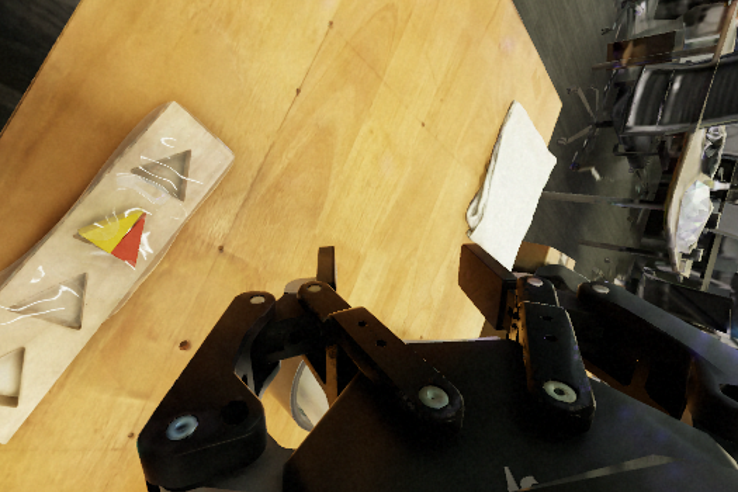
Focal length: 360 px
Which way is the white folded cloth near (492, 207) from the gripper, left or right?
right
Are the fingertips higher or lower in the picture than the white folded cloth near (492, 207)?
lower
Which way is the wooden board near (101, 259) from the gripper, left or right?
left
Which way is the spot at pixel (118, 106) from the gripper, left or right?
left
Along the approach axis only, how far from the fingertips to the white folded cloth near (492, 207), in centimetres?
approx. 31.1cm
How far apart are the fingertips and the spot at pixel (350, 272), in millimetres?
approx. 200mm
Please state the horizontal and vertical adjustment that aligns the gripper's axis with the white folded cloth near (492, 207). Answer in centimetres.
19.9cm right, 7.2cm down
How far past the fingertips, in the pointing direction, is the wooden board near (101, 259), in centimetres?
approx. 3.7cm
